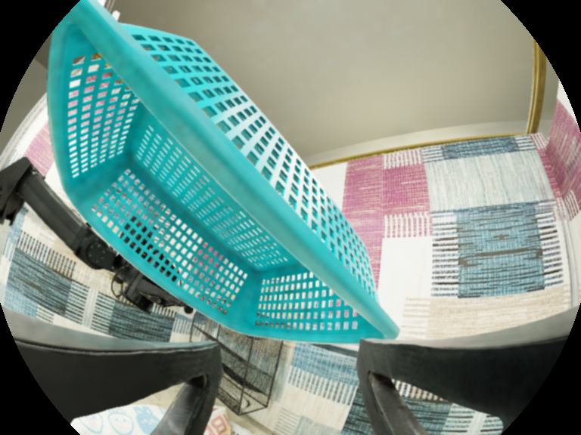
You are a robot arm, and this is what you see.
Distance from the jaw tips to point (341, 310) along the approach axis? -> 16.0 centimeters
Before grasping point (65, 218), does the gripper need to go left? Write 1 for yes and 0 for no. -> 1
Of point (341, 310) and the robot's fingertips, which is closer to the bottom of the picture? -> the robot's fingertips
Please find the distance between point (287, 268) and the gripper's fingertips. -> 24.5 centimeters
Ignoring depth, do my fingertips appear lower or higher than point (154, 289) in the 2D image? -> lower
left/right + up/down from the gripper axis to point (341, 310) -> 5.7 centimeters to the right / 3.4 centimeters down
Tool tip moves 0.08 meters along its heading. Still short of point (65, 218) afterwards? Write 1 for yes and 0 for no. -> 1
